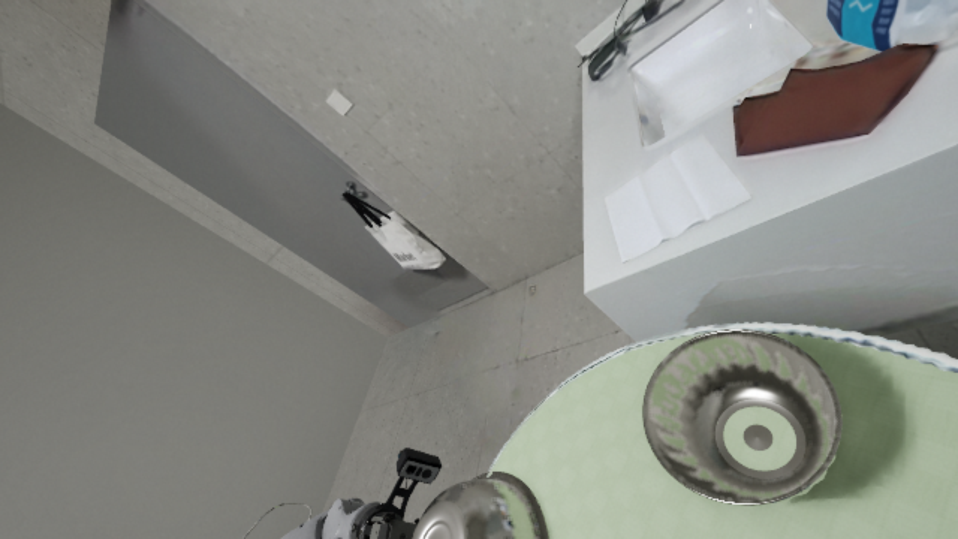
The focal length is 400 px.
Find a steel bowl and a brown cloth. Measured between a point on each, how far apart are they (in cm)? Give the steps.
Steel bowl: at (686, 451), depth ≈ 37.3 cm
Brown cloth: at (888, 83), depth ≈ 54.5 cm
Difference across the image ≈ 55.7 cm
Depth difference = 54.5 − 37.3 = 17.2 cm
Distance = √(difference across the image² + depth difference²) = √(55.7² + 17.2²) = 58.3 cm
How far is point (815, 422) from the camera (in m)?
0.330
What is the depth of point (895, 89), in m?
0.533
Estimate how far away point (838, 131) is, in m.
0.555
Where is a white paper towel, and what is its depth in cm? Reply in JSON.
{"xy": [687, 172], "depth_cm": 72.9}
